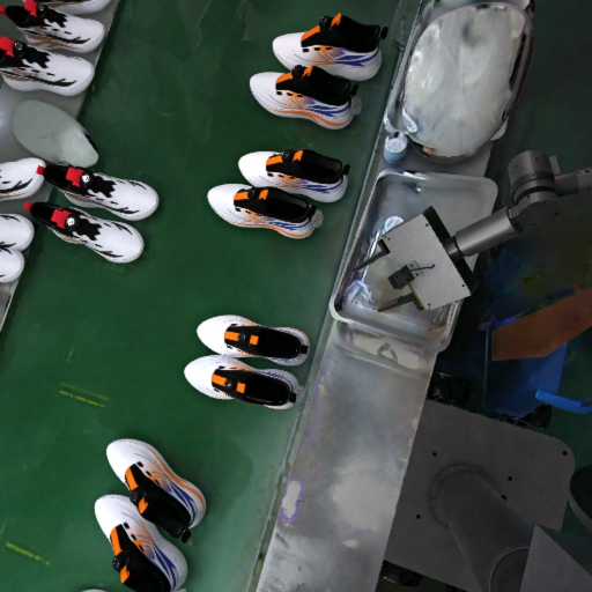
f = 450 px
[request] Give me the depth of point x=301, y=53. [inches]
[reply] 43.2 in
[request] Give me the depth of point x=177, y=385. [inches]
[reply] 42.8 in
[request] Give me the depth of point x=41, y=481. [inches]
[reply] 43.5 in
